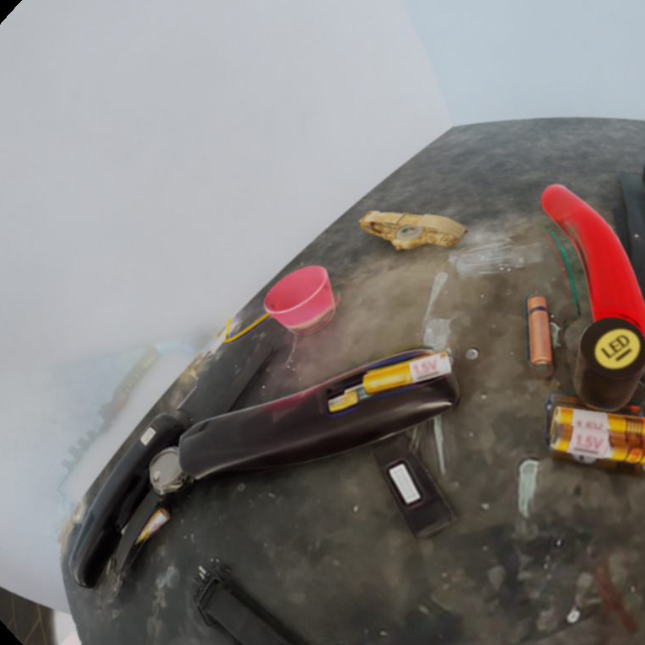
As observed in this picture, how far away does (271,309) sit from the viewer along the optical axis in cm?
25.8

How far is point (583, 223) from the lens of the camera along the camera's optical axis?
5.28 inches

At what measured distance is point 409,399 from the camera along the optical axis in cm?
14.0

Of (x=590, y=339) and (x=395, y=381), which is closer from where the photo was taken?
(x=590, y=339)

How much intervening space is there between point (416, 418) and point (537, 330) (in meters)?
0.081

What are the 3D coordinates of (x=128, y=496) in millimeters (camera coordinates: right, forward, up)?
(-146, 180, -126)

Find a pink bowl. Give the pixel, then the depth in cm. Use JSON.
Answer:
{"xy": [294, 298], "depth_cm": 28.0}

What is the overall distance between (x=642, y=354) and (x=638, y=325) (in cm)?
1.8

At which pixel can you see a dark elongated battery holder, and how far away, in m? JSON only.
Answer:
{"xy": [346, 414], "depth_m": 0.150}

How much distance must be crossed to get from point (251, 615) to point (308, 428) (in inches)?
4.08

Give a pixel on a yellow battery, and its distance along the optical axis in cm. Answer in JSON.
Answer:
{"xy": [410, 372], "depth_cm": 14.2}

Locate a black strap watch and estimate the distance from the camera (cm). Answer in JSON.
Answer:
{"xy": [225, 610], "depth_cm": 10.8}

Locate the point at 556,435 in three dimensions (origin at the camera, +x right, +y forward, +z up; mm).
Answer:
(95, 99, -47)

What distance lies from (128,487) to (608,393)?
0.962ft

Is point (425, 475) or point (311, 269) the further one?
point (311, 269)

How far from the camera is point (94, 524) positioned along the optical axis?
0.165m

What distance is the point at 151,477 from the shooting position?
188 mm

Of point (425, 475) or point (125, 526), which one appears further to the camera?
point (125, 526)

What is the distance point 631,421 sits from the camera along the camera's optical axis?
82 mm

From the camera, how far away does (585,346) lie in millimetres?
100

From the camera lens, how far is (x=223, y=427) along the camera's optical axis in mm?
182

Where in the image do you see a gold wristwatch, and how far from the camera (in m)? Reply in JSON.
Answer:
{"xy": [416, 234], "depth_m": 0.277}
